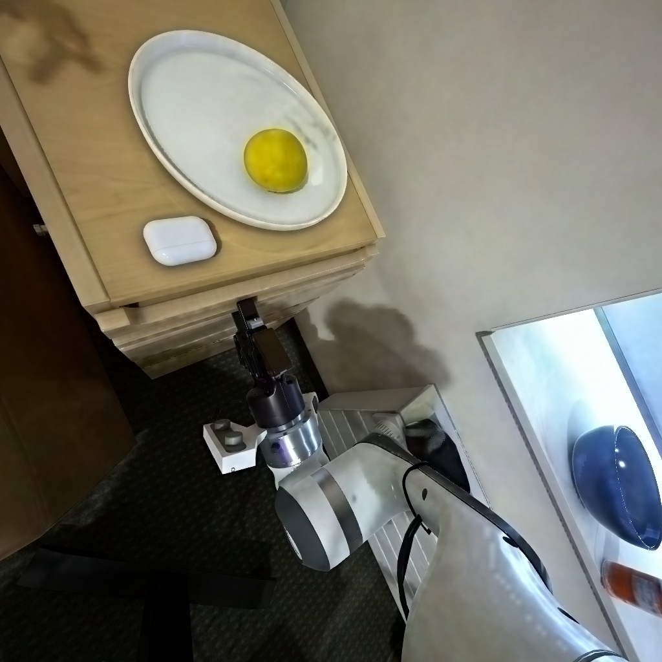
Measured from the camera, the blue bowl at (611, 494) is 16.1 inches away.
The estimated depth of the bottle at (646, 593) from the camera is 15.9 inches.
The segment joining the bottle at (646, 593) and the yellow lemon at (279, 165) has a length of 31.5 inches.
From the viewpoint of this photo, the spot at (67, 176) is 9.4 inches away.
Between the spot at (379, 557) and the yellow lemon at (279, 165), the more distant from the lens is the spot at (379, 557).
Of the spot at (497, 97) and the spot at (391, 201), the one sitting further away is the spot at (391, 201).
Judging by eye, the spot at (507, 456) is 20.7 inches from the camera.
The range from the camera to the spot at (43, 83) is 9.7 inches.
